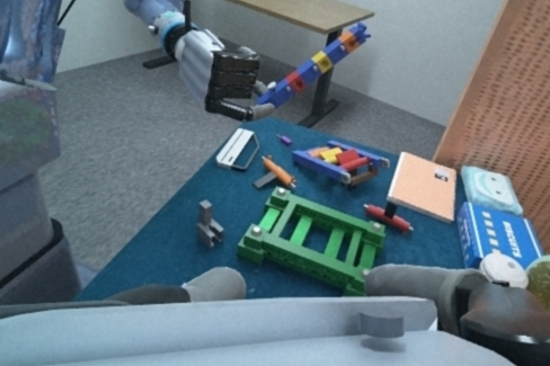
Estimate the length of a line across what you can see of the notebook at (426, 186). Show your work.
Real size ≈ 14.8 cm
Endpoints: (394, 175), (455, 197)
Size in the image = sqrt((455 - 394)^2 + (197 - 175)^2) = 65 px
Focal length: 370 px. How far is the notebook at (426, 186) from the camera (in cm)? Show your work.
Distance from the camera = focal length * real size / size in the image = 370 * 14.8 / 65 = 84.2 cm
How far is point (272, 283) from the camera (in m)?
0.60
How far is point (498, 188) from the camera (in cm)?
87.2
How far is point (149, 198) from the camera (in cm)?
166.7
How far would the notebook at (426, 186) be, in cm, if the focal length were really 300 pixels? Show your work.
Distance from the camera = focal length * real size / size in the image = 300 * 14.8 / 65 = 68.3 cm
